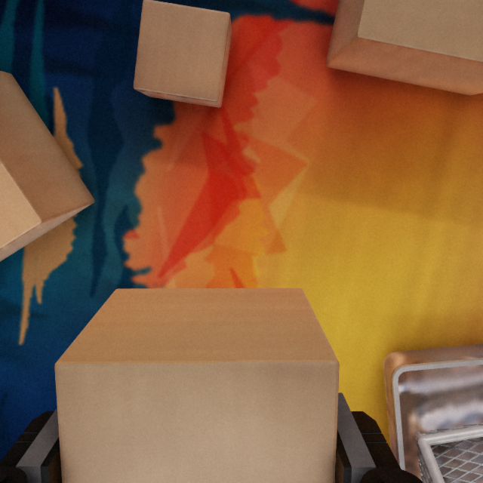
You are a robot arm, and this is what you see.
To be level with the mesh holder at (x=454, y=435), the gripper must still advance 5.7 centimeters.
The side-to-side move that centers the gripper on the mesh holder at (x=454, y=435) is 9.2 centimeters to the right.
